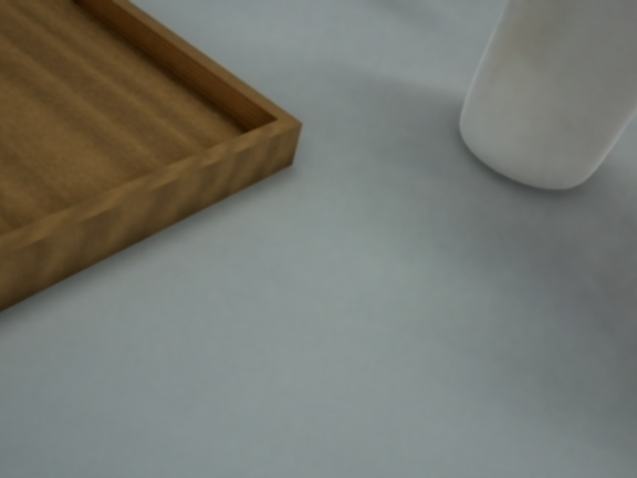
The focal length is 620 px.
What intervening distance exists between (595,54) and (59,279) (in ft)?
0.832

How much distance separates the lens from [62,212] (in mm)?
218

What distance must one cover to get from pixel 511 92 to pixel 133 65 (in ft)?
0.644

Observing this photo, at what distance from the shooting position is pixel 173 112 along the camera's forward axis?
0.304 meters

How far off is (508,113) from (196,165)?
17.0cm

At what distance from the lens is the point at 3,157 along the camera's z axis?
25.5cm

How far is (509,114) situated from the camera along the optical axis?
323 millimetres

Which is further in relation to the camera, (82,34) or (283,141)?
(82,34)

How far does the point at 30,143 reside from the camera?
0.869 feet

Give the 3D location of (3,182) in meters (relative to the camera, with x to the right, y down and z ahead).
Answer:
(-0.121, -0.022, 0.246)

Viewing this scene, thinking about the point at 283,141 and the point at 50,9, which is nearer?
the point at 283,141

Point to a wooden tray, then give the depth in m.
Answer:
[144, 24], 0.325 m

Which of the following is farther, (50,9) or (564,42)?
(50,9)

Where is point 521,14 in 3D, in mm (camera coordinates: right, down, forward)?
(101, -112, 303)

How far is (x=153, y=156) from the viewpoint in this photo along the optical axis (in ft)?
0.909

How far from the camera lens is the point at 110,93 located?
0.994ft

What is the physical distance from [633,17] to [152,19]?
0.778 ft

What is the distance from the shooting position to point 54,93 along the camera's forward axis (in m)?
0.293
